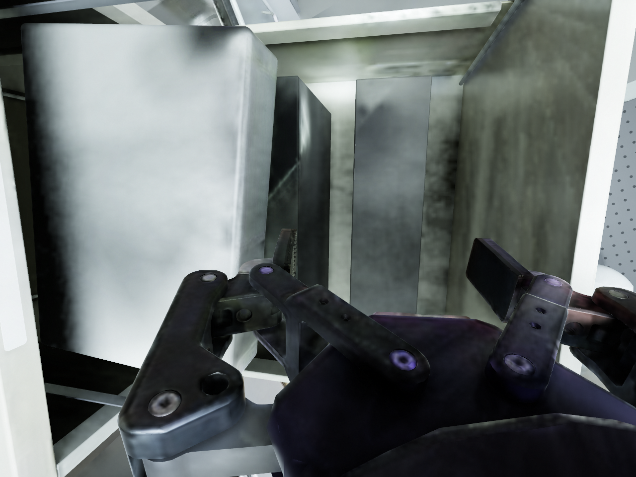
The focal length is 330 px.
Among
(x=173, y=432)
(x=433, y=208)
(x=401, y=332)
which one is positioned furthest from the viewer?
(x=433, y=208)

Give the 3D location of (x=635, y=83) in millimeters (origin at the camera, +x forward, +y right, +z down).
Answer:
(773, 747, -365)

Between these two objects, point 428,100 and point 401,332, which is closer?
point 401,332

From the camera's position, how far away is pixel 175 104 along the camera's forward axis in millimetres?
245

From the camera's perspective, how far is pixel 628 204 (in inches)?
31.60

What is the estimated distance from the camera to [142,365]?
0.073 m

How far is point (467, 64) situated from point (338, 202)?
22.1 centimetres

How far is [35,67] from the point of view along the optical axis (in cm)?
26.6

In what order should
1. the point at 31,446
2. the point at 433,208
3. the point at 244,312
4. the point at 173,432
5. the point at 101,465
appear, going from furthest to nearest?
the point at 101,465
the point at 433,208
the point at 31,446
the point at 244,312
the point at 173,432

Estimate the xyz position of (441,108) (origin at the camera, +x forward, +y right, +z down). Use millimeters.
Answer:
(414, 156, -164)

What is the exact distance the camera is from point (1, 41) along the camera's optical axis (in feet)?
1.146

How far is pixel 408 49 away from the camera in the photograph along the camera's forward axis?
1.076 ft

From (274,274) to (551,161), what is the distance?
6.25 inches

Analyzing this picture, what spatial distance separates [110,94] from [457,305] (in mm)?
393

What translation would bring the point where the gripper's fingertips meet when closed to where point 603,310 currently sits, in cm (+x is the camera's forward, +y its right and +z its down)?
(-6.2, 6.4, 2.2)

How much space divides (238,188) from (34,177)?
190 millimetres

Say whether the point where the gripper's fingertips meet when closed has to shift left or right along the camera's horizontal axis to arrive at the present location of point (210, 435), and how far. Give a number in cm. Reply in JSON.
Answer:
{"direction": "left", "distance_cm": 5.4}

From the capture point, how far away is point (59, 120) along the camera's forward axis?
26.9 centimetres

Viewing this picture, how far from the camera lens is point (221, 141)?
24.2 cm

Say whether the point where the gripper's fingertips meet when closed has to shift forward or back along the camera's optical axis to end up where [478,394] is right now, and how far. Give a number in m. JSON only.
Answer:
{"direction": "back", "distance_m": 0.099}

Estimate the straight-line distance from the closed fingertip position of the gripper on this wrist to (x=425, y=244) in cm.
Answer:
29.7

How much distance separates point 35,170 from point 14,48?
0.160m

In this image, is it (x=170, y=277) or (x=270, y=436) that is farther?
(x=170, y=277)

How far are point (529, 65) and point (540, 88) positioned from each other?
0.028 m

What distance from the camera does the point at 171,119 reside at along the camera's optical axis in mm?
248

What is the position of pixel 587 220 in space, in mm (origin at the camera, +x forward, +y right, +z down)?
(143, 117, -8)
